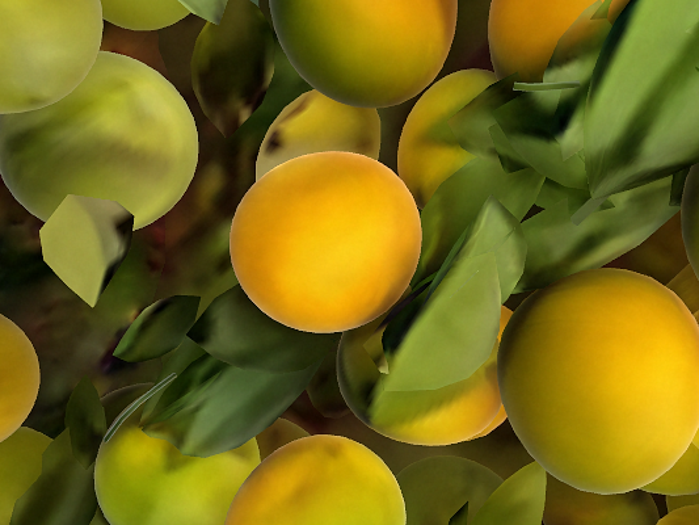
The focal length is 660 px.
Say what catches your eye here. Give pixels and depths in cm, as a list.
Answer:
- orange [329,208]: 16.2 cm

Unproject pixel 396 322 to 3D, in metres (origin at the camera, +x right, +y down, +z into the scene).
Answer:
(0.012, 0.015, 0.168)

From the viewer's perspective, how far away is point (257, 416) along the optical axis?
199 millimetres

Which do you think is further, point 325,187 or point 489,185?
point 489,185

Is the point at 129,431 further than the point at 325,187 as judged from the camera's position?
Yes

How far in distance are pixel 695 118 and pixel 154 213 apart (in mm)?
153

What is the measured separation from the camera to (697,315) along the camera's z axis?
6.88 inches

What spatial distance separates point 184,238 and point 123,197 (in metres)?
0.139

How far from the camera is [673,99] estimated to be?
6.01 inches

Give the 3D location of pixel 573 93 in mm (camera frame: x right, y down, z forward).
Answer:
(54, -41, 161)

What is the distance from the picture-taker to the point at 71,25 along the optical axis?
0.547ft

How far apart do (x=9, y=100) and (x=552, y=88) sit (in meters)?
0.134

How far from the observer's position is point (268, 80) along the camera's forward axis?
22.1cm

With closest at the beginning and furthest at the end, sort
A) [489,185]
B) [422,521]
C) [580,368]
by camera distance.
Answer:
[580,368], [489,185], [422,521]

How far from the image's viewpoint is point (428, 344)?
17.3 cm

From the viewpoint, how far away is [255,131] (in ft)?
1.118

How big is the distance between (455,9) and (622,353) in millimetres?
113

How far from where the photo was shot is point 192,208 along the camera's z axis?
1.112 ft
